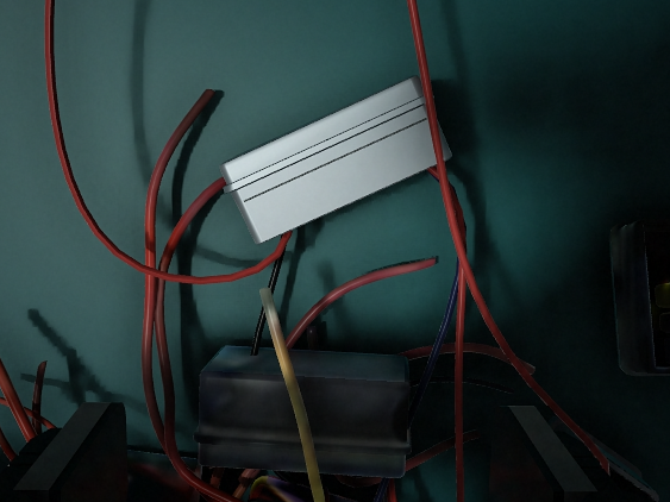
Operator: Can you tell if the point at 480,327 is closer to the camera than the grey module @ 356,421?
Robot: nope
Operator: how far away is the point at 382,111 from the camera in this shot
In cm, please.
Robot: 15.5 cm
Operator: How far do you reckon the point at 587,198 is from the grey module @ 356,421, in cm?
Robot: 7.8 cm
Operator: Under 10 cm from the camera, the point at 659,227?
Robot: nope
Operator: Distance between the point at 480,327 and the point at 170,138 please
In cm, please.
Robot: 8.6 cm
